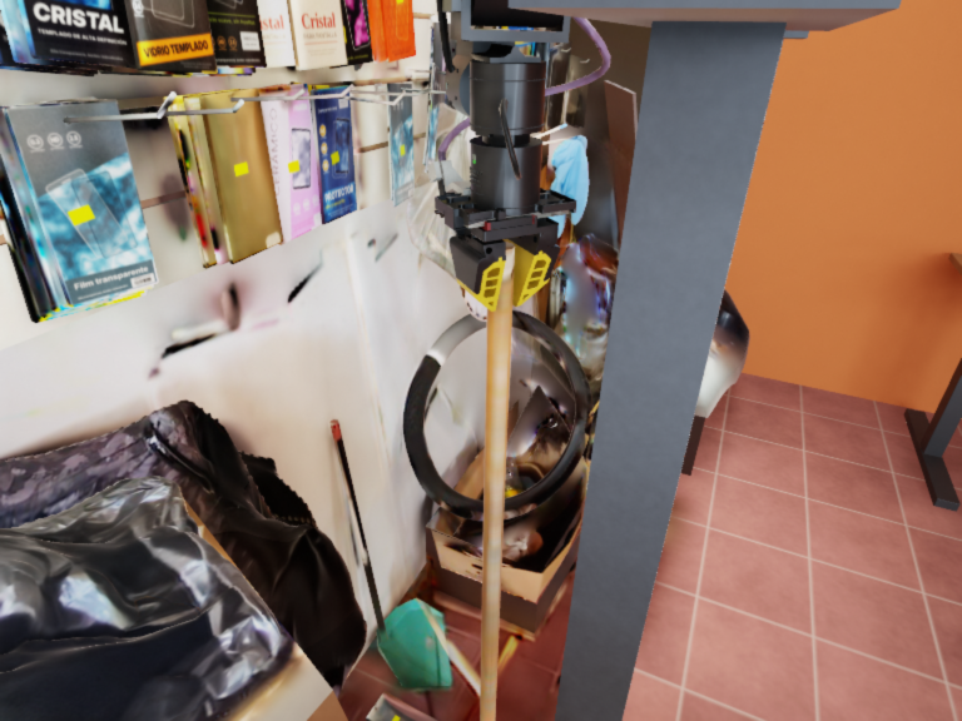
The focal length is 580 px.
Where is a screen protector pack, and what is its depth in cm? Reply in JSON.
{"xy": [117, 262], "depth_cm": 57.3}
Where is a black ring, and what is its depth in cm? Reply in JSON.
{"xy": [432, 359], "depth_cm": 145.8}
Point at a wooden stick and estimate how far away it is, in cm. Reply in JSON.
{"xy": [495, 349], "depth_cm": 55.0}
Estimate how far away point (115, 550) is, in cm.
48.2
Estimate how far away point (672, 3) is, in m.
0.125
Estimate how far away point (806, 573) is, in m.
1.816
